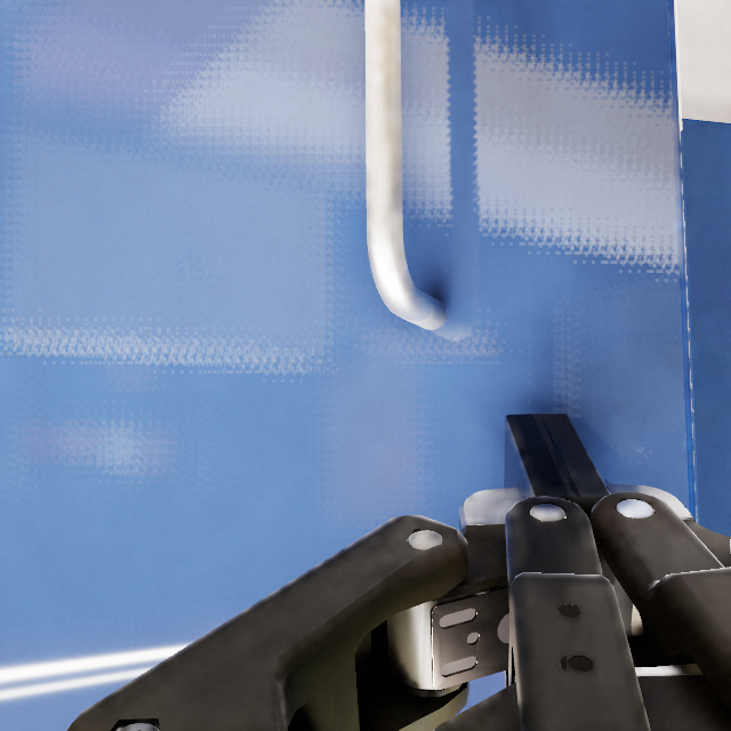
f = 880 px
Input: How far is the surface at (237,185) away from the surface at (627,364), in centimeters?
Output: 10.1cm
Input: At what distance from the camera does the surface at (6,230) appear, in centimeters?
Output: 23.9cm
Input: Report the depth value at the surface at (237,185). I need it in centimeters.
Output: 21.2cm
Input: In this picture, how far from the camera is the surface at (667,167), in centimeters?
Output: 17.4cm
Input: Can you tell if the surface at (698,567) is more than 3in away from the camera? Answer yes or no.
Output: yes
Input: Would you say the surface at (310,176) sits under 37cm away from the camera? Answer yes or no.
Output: yes
